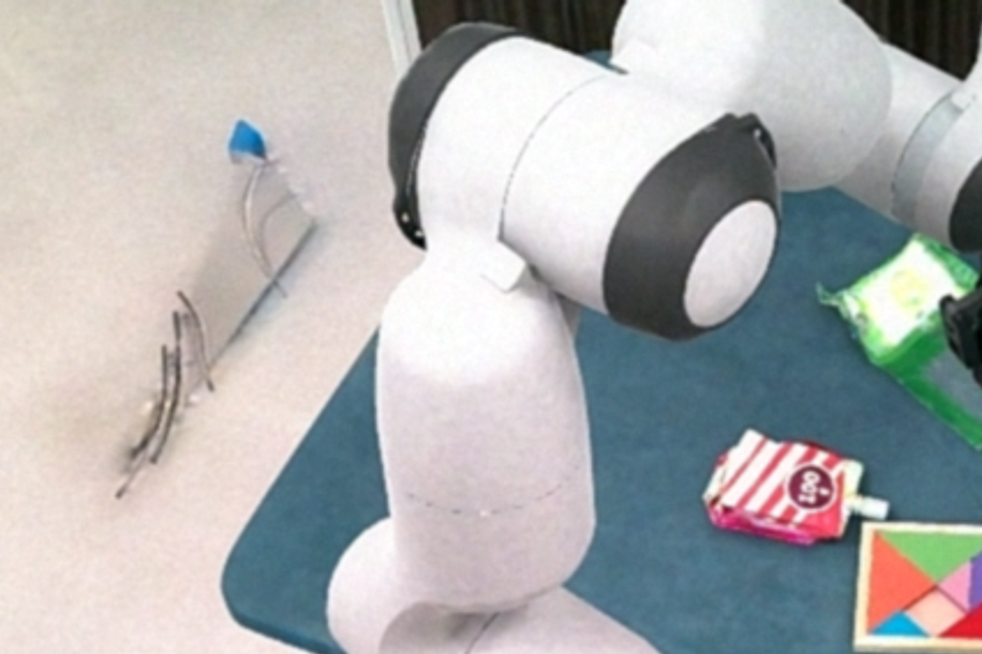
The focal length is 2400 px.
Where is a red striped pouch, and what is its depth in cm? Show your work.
Pixel: (802, 472)
Edge pixels: (714, 472), (861, 504)
Size in the image = sqrt((861 - 714)**2 + (504 - 472)**2) = 150 px
Physical size ~ 12.5 cm
Depth = focal length * physical size / size in the image = 2400 * 12.5 / 150 = 200.0 cm
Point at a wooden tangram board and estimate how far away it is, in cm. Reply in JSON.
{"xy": [939, 608], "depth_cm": 182.7}
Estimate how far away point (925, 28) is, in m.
2.47
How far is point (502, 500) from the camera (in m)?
1.22
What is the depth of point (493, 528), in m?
1.24
